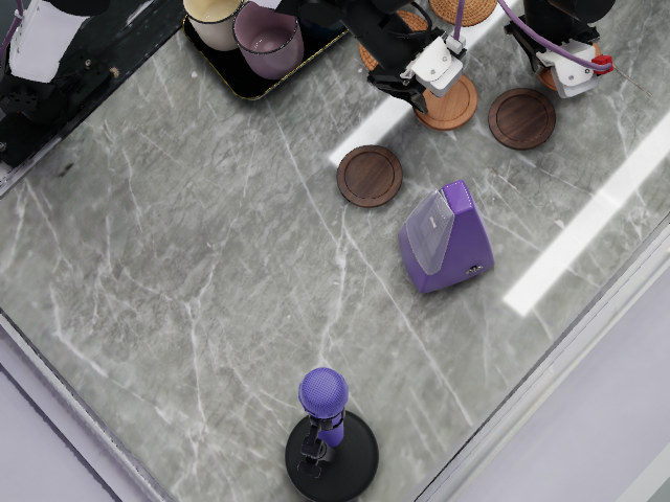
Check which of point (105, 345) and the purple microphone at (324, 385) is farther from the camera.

Point (105, 345), I'd say.

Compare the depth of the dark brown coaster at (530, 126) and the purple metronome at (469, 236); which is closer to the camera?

the purple metronome

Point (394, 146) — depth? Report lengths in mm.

Roughly 1161 mm from the viewpoint.

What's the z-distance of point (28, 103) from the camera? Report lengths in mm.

Around 1129 mm.

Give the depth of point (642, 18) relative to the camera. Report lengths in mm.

It's about 1168 mm away.

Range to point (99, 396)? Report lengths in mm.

The camera is 1115 mm from point (99, 396).

